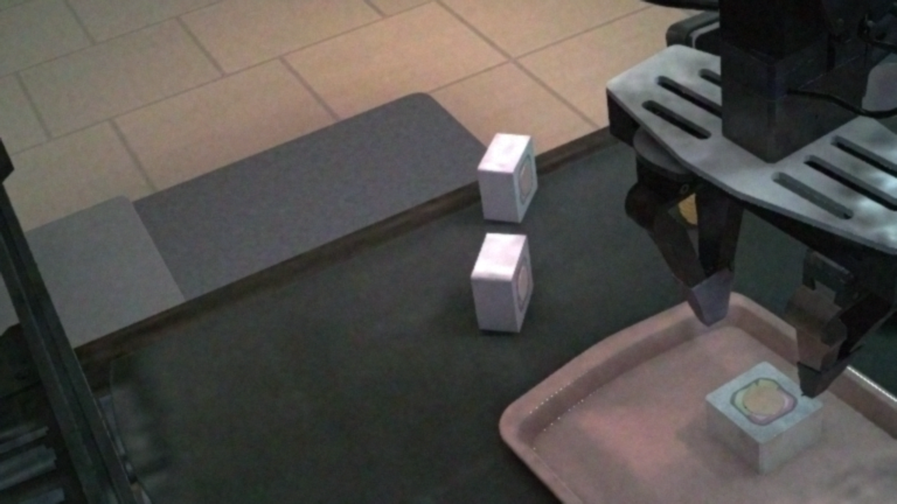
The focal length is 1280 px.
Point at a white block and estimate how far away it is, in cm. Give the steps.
Pixel: (506, 295)
Edges: (501, 234), (501, 331)
Apparent span = 331 - 234 = 97 px
Physical span ~ 5.0 cm
Depth = focal length * physical span / apparent span = 1280 * 5.0 / 97 = 66.0 cm
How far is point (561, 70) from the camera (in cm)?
231.9
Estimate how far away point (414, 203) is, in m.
2.053
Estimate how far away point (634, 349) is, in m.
0.624
